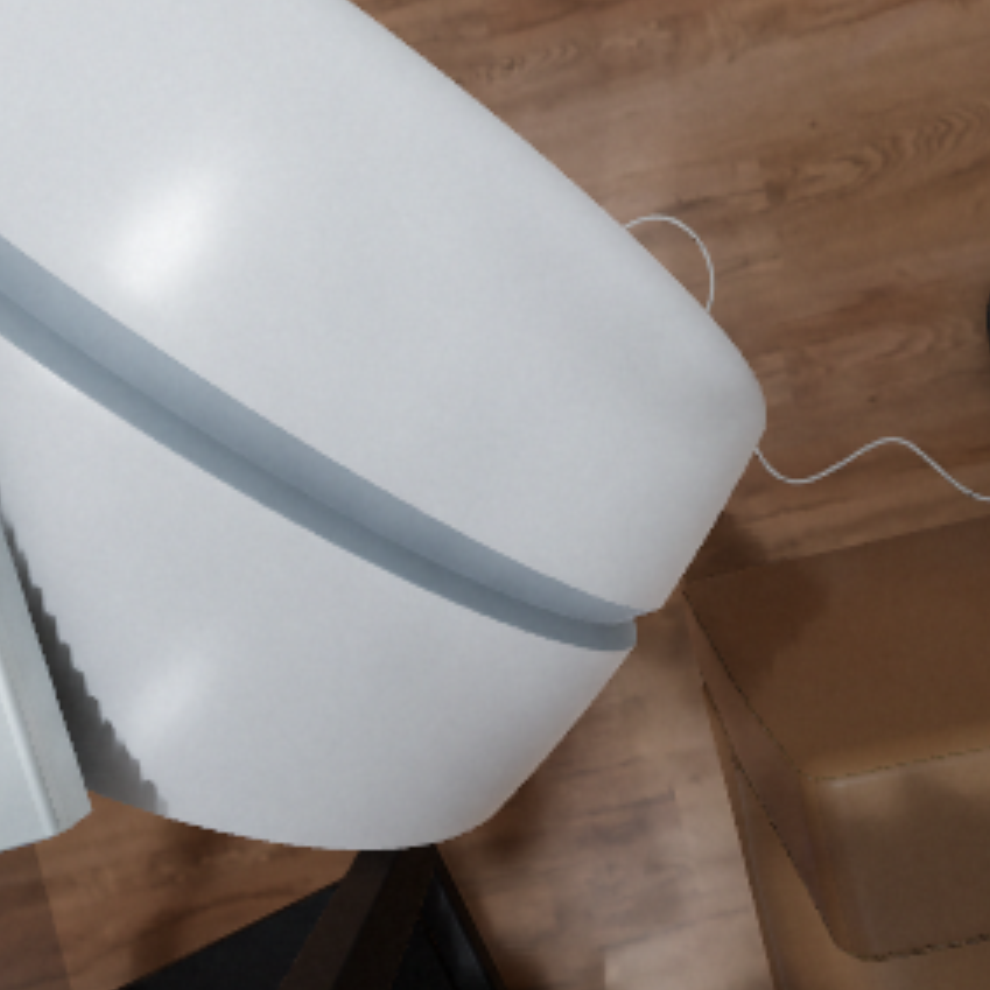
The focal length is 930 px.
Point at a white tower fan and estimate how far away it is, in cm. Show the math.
Location: (190, 190)
Endpoints: (21, 582), (443, 75)
Apparent span = sqrt((443 - 21)^2 + (582 - 75)^2) = 660 px
Actual span ≈ 8.8 cm
Depth = focal length * actual span / apparent span = 930 * 8.8 / 660 = 12.4 cm
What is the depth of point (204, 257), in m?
0.122
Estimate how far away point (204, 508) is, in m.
0.125
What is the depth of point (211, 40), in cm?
12.3
